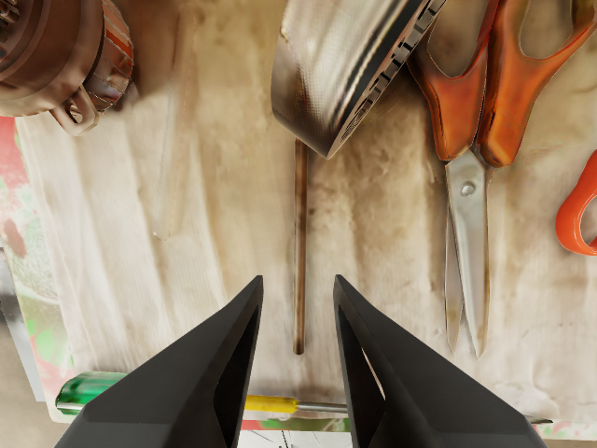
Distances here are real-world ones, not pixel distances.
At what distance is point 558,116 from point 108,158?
29.9cm

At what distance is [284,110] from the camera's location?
79 millimetres

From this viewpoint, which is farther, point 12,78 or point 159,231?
point 159,231

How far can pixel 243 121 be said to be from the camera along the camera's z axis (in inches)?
5.63

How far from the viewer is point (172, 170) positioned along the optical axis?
0.15m

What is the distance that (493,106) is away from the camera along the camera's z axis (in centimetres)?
11.7

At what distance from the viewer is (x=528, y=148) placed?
0.13m

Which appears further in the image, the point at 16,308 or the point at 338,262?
the point at 16,308

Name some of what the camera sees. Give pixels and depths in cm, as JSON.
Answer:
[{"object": "small orange handled scissors", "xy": [570, 212], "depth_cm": 12.3}, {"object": "brown rod", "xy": [300, 169], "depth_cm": 13.5}, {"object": "large orange handled scissors", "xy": [450, 121], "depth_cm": 12.0}]

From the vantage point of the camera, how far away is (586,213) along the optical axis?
13.0 centimetres

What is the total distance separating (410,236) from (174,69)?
0.20 meters

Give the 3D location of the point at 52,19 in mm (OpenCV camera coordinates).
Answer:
(-110, -92, 94)

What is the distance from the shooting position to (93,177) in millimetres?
159

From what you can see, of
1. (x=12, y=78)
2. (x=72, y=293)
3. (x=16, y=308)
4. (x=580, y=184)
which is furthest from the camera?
(x=16, y=308)

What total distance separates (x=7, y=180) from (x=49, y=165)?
1.69 inches

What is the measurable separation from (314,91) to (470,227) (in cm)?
12.9

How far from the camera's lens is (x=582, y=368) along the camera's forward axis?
5.59 inches

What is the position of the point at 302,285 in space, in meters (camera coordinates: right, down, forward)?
(0.003, 0.043, 0.146)
